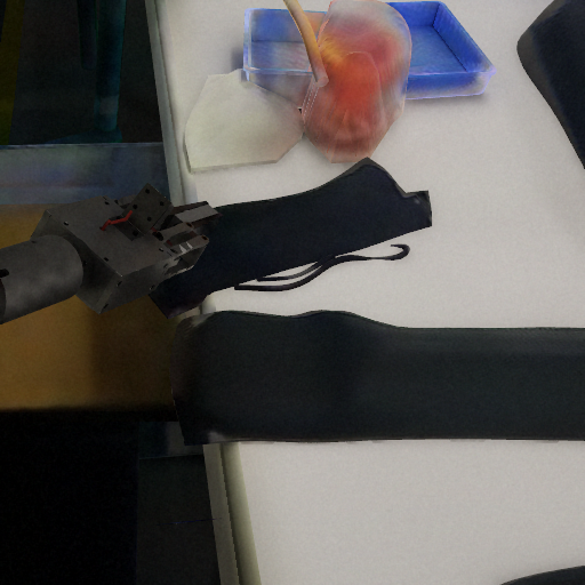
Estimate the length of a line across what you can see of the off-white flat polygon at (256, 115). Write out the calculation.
True size: about 13.6 cm
Opposite edges: (187, 123), (300, 111)
Size in the image = sqrt((300 - 187)^2 + (123 - 111)^2) = 114 px
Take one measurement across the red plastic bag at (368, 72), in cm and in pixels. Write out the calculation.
True size: about 12.1 cm
Opposite edges: (309, 82), (410, 66)
Size in the image = sqrt((410 - 309)^2 + (82 - 66)^2) = 102 px
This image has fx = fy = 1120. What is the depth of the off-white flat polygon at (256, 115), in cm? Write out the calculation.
Depth = focal length * true size / size in the image = 1120 * 13.6 / 114 = 133.6 cm
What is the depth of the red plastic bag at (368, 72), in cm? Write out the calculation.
Depth = focal length * true size / size in the image = 1120 * 12.1 / 102 = 132.9 cm
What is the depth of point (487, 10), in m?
1.62
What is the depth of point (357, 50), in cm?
125.8
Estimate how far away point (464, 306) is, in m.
1.06
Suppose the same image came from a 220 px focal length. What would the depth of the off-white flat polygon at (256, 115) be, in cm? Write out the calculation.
Depth = focal length * true size / size in the image = 220 * 13.6 / 114 = 26.2 cm
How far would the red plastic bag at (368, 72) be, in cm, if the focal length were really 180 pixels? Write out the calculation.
Depth = focal length * true size / size in the image = 180 * 12.1 / 102 = 21.4 cm
